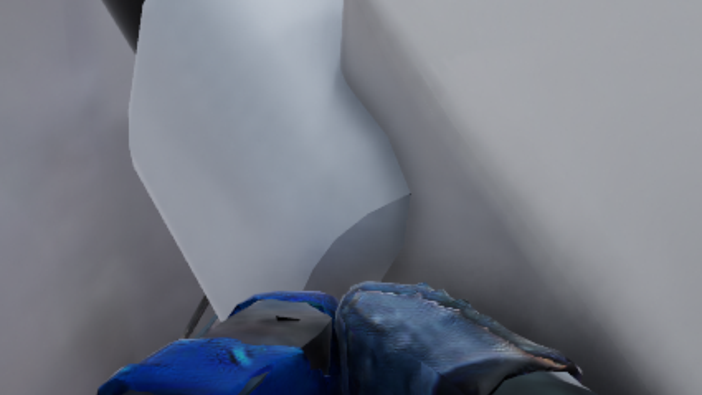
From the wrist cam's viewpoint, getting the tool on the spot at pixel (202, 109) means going up.
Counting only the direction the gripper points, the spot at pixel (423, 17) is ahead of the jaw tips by seven millimetres.
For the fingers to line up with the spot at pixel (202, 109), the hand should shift fourteen millimetres left.
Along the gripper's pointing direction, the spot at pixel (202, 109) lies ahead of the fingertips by thirteen millimetres.
